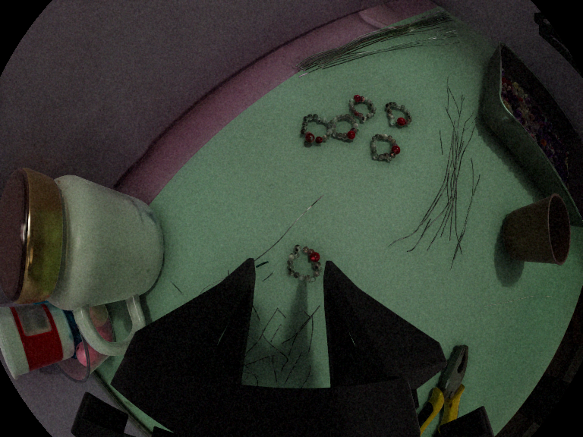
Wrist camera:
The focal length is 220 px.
depth to the pliers located at (451,379) (centimeters): 12.9
measured depth of the beaded ring located at (311,253) (centimeters): 15.8
lens-to-red white container located at (58,315) distance (centimeters): 10.5
